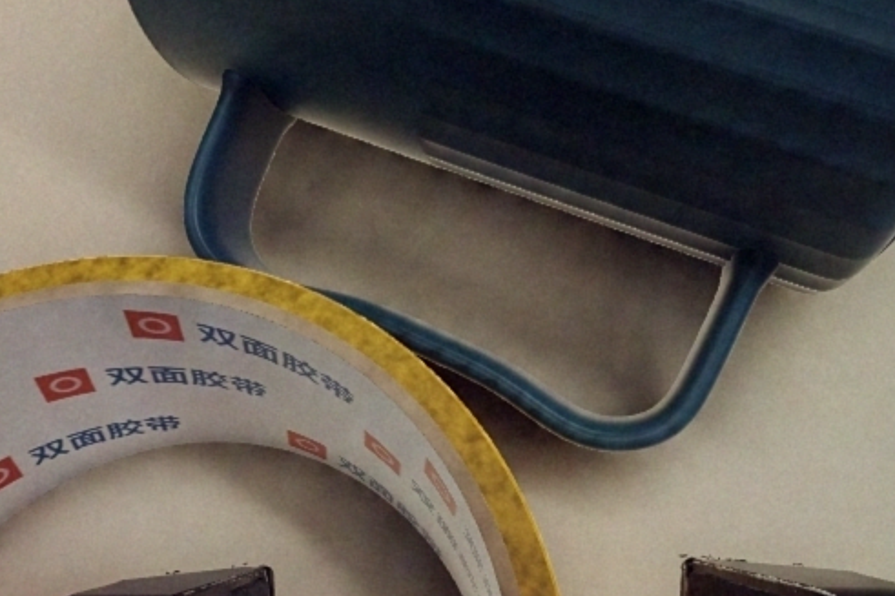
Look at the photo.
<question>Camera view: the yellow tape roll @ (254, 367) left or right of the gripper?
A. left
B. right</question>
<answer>A</answer>
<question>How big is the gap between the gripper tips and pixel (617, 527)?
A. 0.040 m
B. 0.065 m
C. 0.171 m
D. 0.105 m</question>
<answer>A</answer>
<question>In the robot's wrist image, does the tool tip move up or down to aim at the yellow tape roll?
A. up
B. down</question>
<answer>A</answer>
